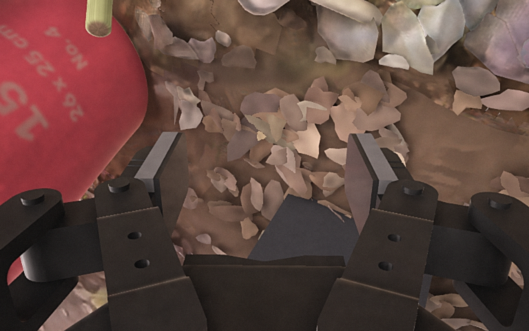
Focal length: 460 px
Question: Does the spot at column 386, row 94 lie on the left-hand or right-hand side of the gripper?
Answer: Right.

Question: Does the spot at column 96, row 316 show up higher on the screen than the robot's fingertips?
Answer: No.

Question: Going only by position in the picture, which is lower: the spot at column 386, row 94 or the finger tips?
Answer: The finger tips.

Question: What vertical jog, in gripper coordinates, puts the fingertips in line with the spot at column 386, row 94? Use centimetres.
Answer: Down 2.9 centimeters.

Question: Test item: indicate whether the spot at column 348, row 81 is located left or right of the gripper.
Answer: Right.

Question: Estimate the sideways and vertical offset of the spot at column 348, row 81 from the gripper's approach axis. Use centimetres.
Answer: Right 6.0 centimeters, down 2.3 centimeters.

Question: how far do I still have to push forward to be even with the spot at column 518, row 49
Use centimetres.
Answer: 12.8 centimeters.

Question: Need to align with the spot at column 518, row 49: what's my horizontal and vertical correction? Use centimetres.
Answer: Right 14.3 centimeters, up 1.3 centimeters.

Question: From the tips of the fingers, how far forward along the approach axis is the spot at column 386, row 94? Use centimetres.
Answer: 17.9 centimeters.

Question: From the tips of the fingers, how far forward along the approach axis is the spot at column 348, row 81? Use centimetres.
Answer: 19.6 centimeters.

